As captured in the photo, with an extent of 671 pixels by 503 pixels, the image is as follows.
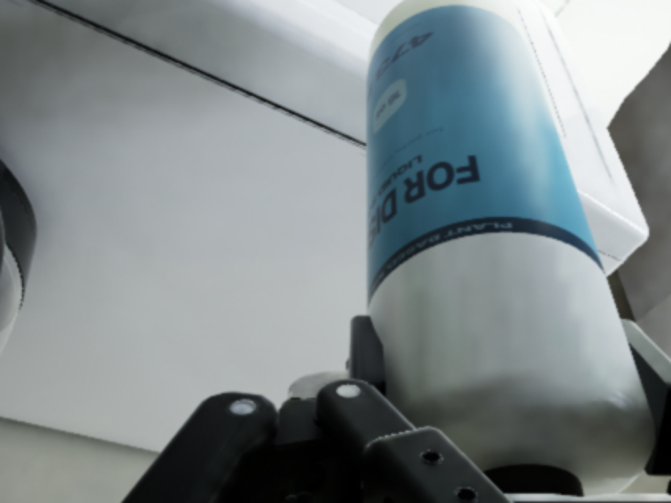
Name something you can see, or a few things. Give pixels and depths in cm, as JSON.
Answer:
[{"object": "bottle", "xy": [505, 269], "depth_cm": 13.6}]

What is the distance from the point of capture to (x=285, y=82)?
316 mm

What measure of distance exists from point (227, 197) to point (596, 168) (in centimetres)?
21.8

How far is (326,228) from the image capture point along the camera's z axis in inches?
14.87

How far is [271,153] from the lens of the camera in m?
0.342

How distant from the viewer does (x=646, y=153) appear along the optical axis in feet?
3.714

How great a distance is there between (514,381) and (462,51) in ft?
0.387

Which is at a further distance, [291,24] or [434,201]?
[291,24]

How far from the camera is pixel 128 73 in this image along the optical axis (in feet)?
1.030

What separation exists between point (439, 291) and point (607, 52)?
578mm

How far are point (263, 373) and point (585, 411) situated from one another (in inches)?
14.90

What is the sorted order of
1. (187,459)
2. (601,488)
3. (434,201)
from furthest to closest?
(434,201) → (601,488) → (187,459)

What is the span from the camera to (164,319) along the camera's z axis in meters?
0.439

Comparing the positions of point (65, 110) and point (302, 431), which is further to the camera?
point (65, 110)

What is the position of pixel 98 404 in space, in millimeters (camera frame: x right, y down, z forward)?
(-178, 116, 513)

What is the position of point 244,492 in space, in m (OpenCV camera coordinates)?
(-0.015, 0.041, 0.113)

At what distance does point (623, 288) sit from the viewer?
1.071 metres

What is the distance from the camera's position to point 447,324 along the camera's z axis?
0.131m
